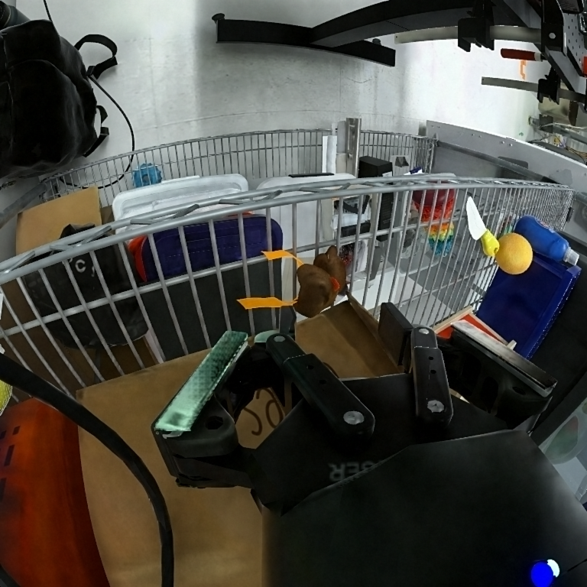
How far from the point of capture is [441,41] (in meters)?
0.815

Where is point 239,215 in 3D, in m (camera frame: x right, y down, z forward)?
(-0.035, -0.051, 0.182)

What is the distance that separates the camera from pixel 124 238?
0.490ft

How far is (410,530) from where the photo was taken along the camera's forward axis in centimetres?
2.7

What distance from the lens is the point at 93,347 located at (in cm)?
56.6

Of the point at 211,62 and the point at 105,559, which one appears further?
the point at 211,62

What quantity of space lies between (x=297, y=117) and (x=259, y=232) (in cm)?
51.7

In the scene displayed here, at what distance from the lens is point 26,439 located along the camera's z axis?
12.5cm

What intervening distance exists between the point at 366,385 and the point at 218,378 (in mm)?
51

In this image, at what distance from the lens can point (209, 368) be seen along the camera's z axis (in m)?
0.094

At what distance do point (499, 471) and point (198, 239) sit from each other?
0.570 metres

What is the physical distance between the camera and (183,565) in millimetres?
96

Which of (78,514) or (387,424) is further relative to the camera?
(78,514)

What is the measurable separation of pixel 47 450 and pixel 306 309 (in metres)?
0.220

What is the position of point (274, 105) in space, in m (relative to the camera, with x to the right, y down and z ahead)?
(-0.062, -0.596, 0.773)

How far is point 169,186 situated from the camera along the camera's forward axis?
51.3cm

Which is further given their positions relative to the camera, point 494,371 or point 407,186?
point 407,186
